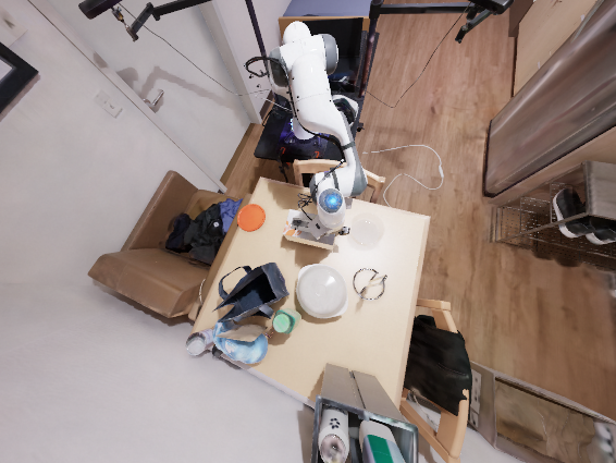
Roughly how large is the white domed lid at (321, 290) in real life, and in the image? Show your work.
True span: about 19.3 cm
Edge pixels: (321, 265), (321, 317)
Apparent span = 317 - 265 = 52 px
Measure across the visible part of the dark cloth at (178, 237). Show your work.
True span: about 28.5 cm
Edge pixels: (177, 252), (180, 214)
Apparent span = sqrt((180 - 177)^2 + (252 - 214)^2) = 38 px
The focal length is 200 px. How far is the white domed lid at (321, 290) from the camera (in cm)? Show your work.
Distance from the camera = focal length * true span / apparent span = 200 * 19.3 / 52 = 74.2 cm
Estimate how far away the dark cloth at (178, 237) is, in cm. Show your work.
Distance from the camera = focal length * true span / apparent span = 200 * 28.5 / 38 = 150.0 cm
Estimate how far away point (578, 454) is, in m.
1.031
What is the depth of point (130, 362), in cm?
67.5
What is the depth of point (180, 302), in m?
0.971
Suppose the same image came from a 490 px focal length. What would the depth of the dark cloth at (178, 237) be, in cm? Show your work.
Distance from the camera = focal length * true span / apparent span = 490 * 28.5 / 38 = 367.5 cm
